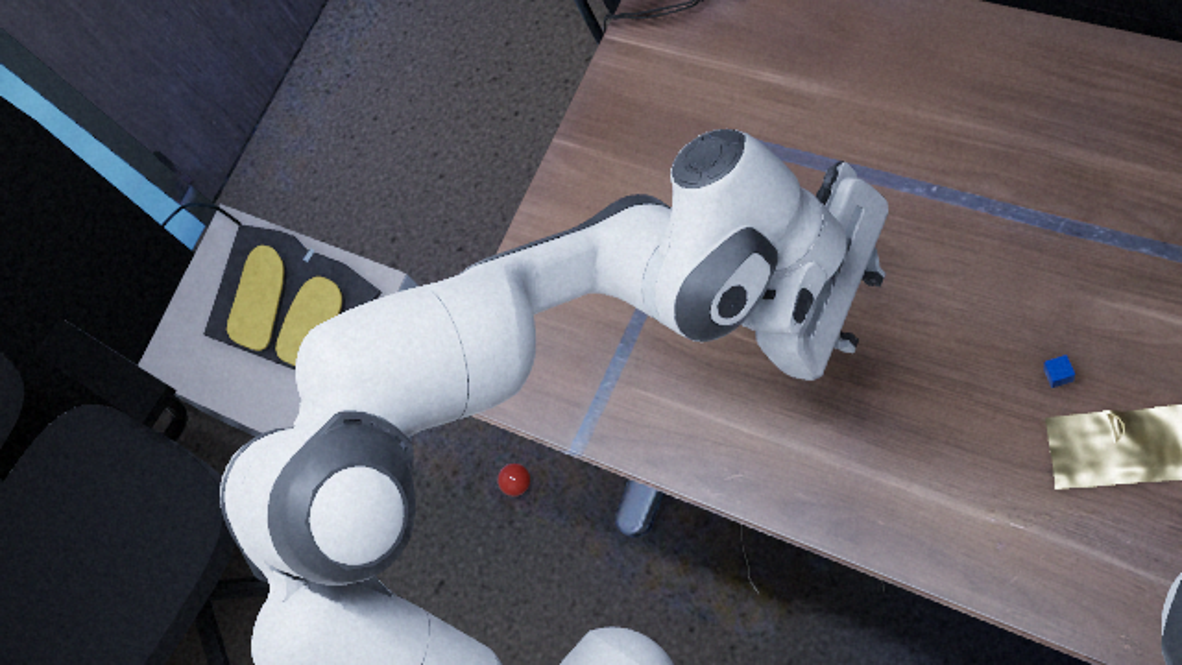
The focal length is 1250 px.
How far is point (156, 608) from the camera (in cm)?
204.8
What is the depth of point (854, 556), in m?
1.392
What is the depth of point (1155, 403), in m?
1.364
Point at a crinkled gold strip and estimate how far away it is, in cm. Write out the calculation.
Location: (1099, 466)
Edge pixels: (1113, 410), (1119, 483)
Size in the image = √((1119 − 1113)² + (483 − 410)²) = 73 px
Physical size ≈ 8.1 cm
Distance from the camera = focal length × physical size / size in the image = 1250 × 8.1 / 73 = 138.7 cm
